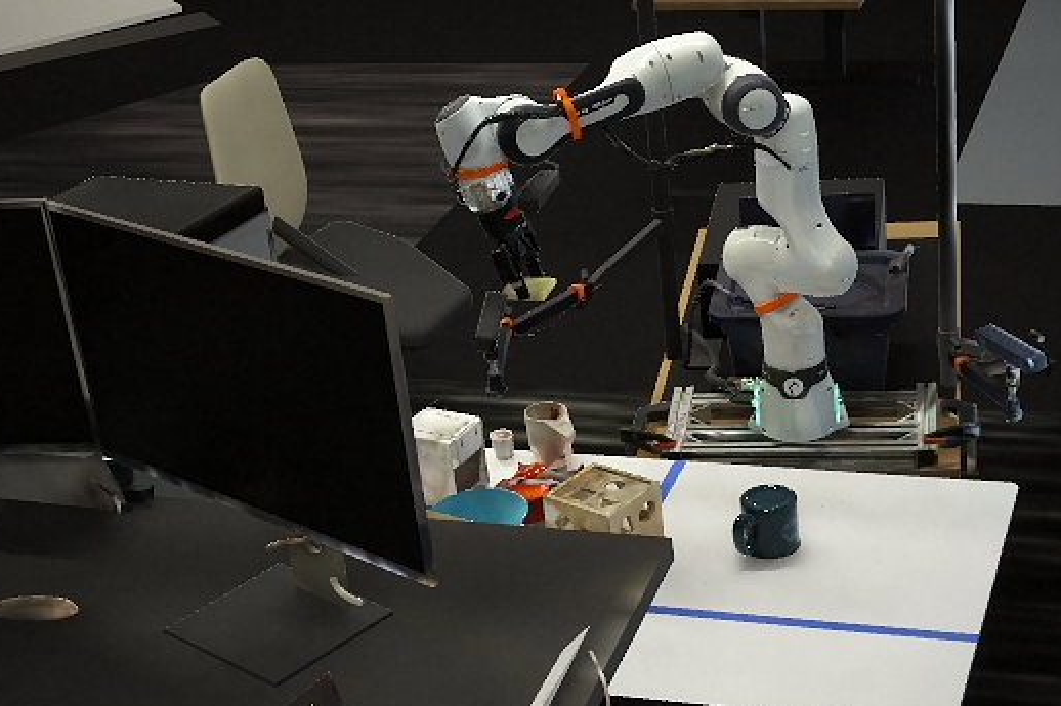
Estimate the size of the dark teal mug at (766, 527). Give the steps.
True size ≈ 12.7 cm
Edge pixels: (766, 485), (766, 558)
Size in pixels = 558 − 485 = 73 px
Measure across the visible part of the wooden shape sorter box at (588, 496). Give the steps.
True size ≈ 19.7 cm
Edge pixels: (545, 493), (661, 502)
Size in pixels = √((661 − 545)² + (502 − 493)²) = 116 px
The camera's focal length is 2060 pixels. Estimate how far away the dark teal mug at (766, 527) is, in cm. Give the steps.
Depth = focal length × true size / size in pixels = 2060 × 12.7 / 73 = 358.4 cm
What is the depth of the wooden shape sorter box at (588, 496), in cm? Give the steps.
Depth = focal length × true size / size in pixels = 2060 × 19.7 / 116 = 349.8 cm
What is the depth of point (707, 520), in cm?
360.6
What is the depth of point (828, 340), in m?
3.934
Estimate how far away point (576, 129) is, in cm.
337.7
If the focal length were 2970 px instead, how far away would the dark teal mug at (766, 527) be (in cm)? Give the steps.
Depth = focal length × true size / size in pixels = 2970 × 12.7 / 73 = 516.7 cm
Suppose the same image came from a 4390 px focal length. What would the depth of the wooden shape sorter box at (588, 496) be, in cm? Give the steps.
Depth = focal length × true size / size in pixels = 4390 × 19.7 / 116 = 745.5 cm
